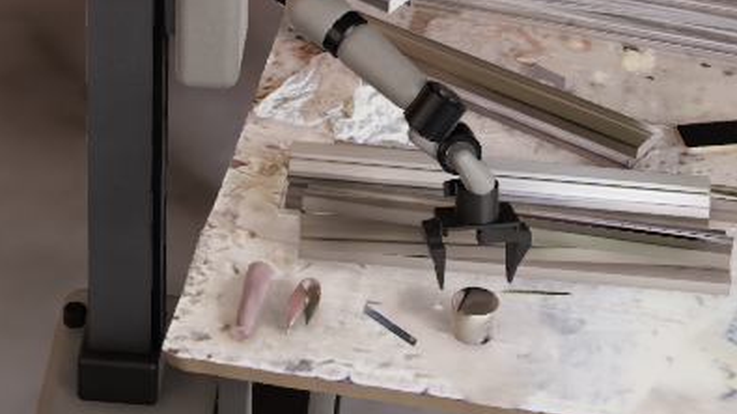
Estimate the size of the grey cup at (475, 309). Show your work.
Physical size ≈ 8.1 cm
Edge pixels: (475, 287), (475, 345)
Size in pixels = 345 - 287 = 58 px
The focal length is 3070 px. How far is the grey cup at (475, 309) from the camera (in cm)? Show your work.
Distance from the camera = focal length · physical size / size in pixels = 3070 · 8.1 / 58 = 428.7 cm
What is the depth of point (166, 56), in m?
4.629
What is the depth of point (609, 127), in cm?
440.2
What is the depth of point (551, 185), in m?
4.303
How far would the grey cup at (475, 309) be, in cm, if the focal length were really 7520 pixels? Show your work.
Distance from the camera = focal length · physical size / size in pixels = 7520 · 8.1 / 58 = 1050.2 cm
